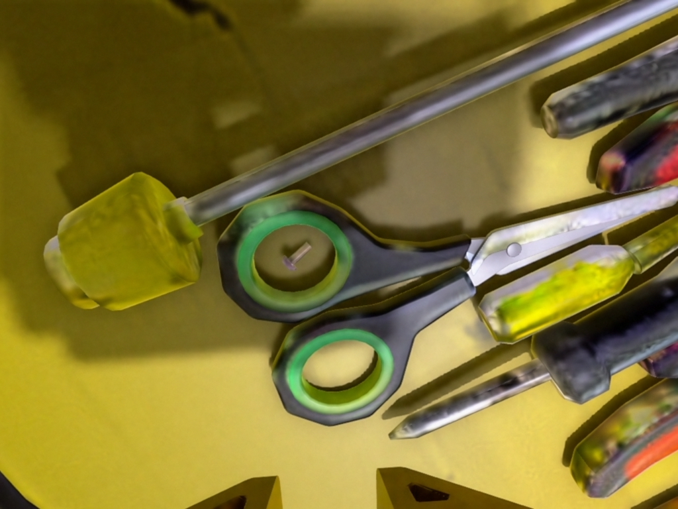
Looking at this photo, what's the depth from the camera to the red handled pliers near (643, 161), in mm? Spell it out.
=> one hundred twenty-one millimetres
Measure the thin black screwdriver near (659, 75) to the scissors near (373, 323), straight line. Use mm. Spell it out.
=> ninety-one millimetres
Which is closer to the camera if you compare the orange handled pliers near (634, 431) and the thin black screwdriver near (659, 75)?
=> the thin black screwdriver
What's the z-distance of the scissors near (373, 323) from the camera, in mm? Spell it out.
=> one hundred thirty-six millimetres
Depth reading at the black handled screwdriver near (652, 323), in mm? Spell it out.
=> one hundred thirty millimetres
